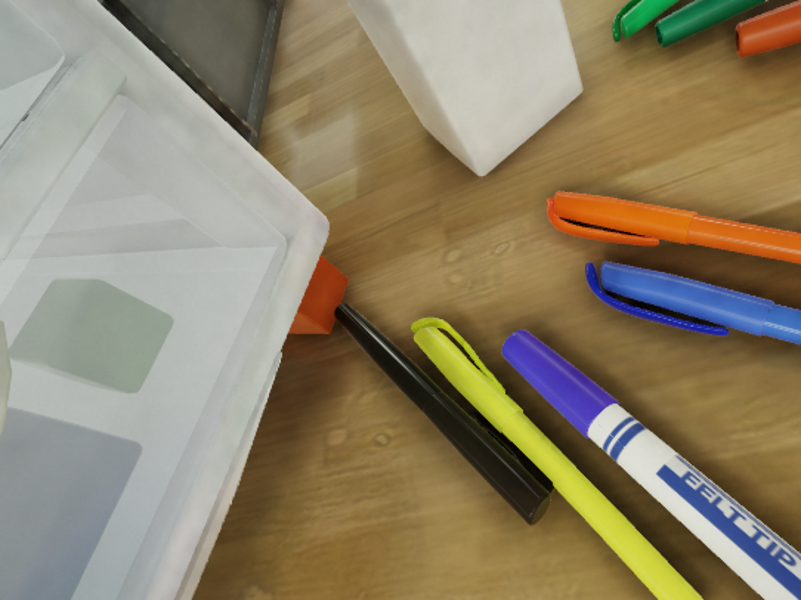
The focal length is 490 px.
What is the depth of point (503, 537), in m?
0.164
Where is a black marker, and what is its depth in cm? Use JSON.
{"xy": [411, 377], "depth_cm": 19.5}
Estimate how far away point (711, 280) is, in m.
0.173
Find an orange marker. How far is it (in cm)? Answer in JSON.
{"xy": [757, 241], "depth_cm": 16.2}
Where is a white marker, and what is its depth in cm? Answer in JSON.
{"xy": [637, 455], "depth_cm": 14.3}
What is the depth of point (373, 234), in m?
0.262
